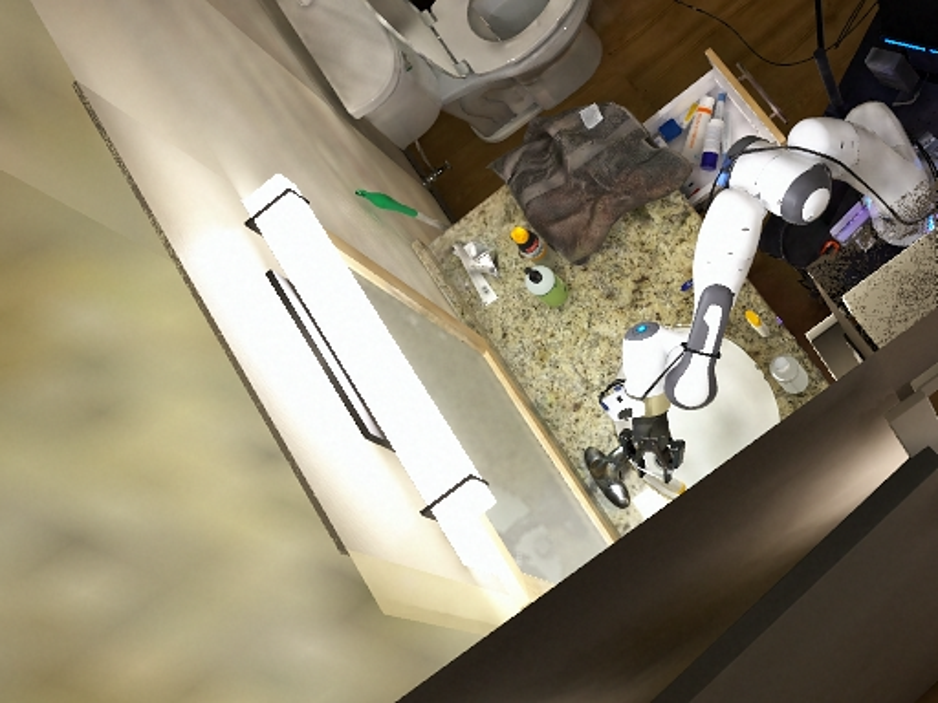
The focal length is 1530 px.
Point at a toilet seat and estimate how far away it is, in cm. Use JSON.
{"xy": [475, 54], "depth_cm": 422.0}
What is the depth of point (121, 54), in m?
2.40
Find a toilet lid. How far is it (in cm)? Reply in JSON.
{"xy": [414, 24], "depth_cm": 418.5}
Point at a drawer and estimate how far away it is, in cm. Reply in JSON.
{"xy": [753, 125], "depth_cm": 352.0}
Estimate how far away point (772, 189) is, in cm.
276.6
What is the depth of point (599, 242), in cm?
346.1
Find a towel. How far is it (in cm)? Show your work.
Position in the image: (579, 183)
Endpoints: (532, 226), (638, 121)
Apparent span = √((638 - 532)² + (226 - 121)²) = 149 px
Physical span ≈ 34.3 cm
Distance = focal length · physical span / apparent span = 1530 · 34.3 / 149 = 352.2 cm
